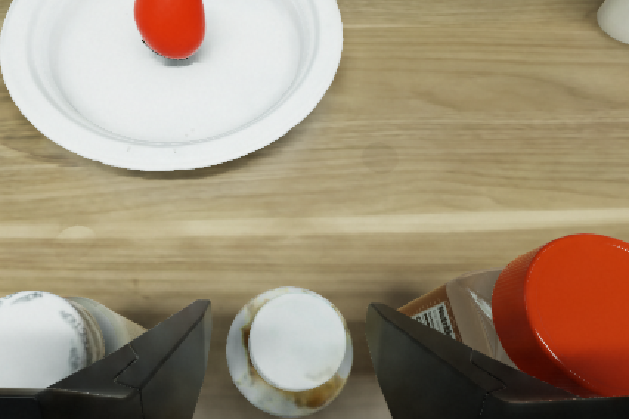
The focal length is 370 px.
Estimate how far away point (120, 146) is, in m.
0.205
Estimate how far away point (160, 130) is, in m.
0.233
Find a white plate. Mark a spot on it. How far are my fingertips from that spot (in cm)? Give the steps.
Where the fingertips would meet: at (289, 319), depth ≈ 11.3 cm
White plate: at (146, 121), depth ≈ 23.5 cm
Ahead = object depth − fingertip depth = 23.5 − 11.3 = 12.2 cm
Right of the fingertips ≈ -8.3 cm
Down from the fingertips ≈ -10.6 cm
Straight-line distance = √(ahead² + right² + down²) = √(12.2² + (-8.3)² + (-10.6)²) = 18.2 cm
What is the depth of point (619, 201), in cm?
22.5
